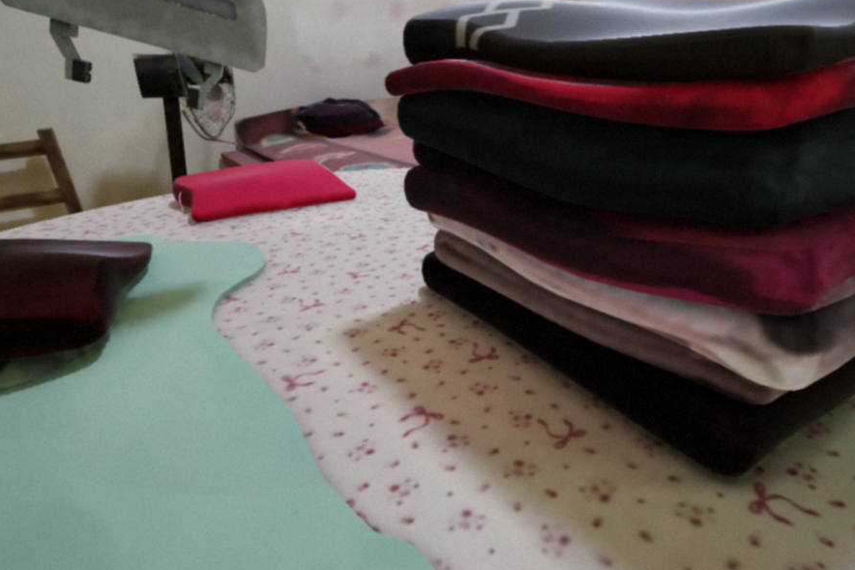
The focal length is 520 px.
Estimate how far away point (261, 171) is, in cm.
87.1
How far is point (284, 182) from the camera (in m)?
0.84
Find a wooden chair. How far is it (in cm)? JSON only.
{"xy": [3, 202], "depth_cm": 159.5}
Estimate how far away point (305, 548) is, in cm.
23.8
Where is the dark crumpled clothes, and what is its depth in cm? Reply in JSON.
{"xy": [331, 126], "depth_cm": 191.2}
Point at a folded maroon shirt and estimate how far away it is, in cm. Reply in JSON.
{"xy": [76, 301], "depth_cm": 39.2}
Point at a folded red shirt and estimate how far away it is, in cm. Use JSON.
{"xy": [778, 105], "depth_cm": 20.9}
